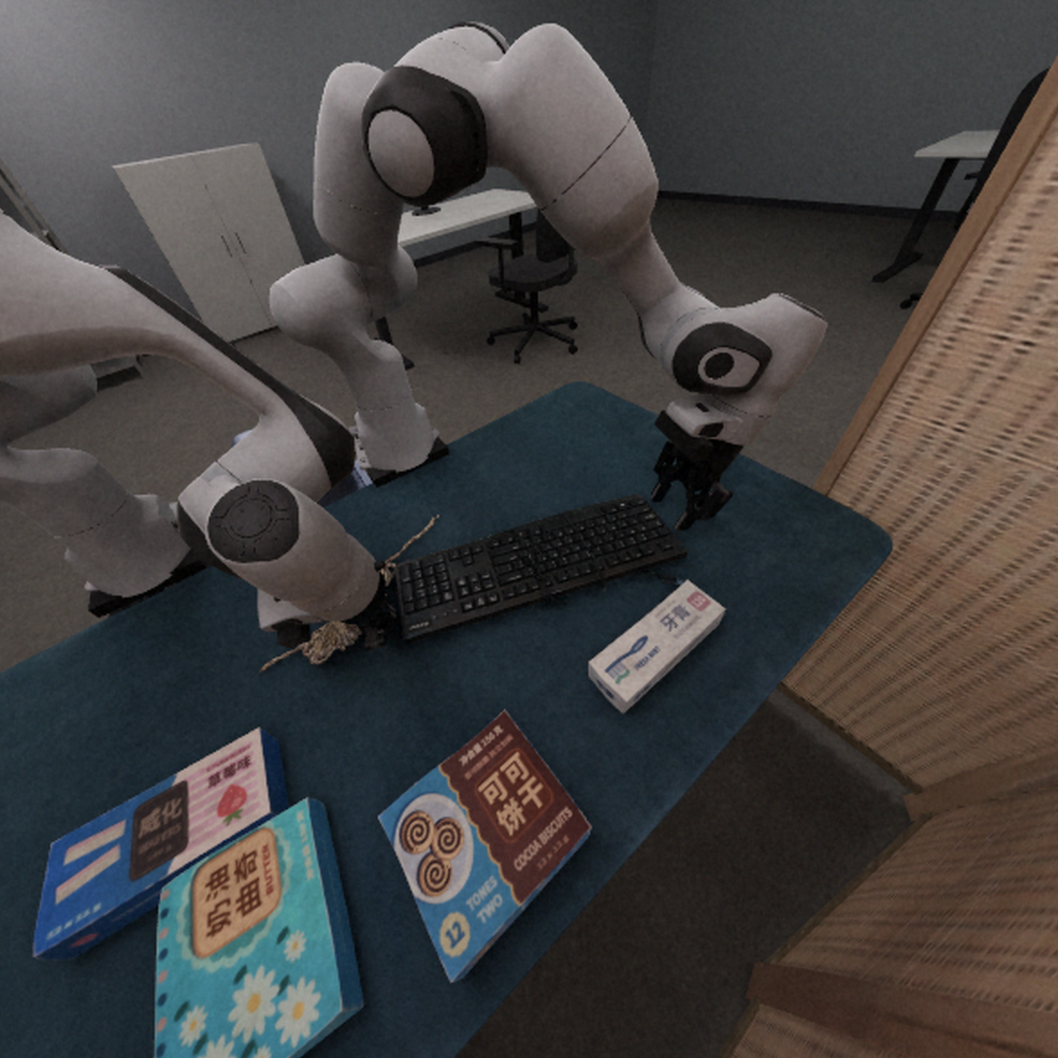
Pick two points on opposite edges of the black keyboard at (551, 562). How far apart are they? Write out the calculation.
Actual size ≈ 44.3 cm
Edges: (397, 595), (675, 536)
Size in the image = √((675 − 397)² + (595 − 536)²) = 284 px
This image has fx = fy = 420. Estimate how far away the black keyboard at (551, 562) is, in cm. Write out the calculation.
Depth = focal length × actual size / size in the image = 420 × 44.3 / 284 = 65.5 cm
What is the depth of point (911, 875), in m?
0.723
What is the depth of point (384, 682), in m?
0.573
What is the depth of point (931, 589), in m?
0.717
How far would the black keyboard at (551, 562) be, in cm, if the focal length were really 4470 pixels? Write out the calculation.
Depth = focal length × actual size / size in the image = 4470 × 44.3 / 284 = 697.3 cm
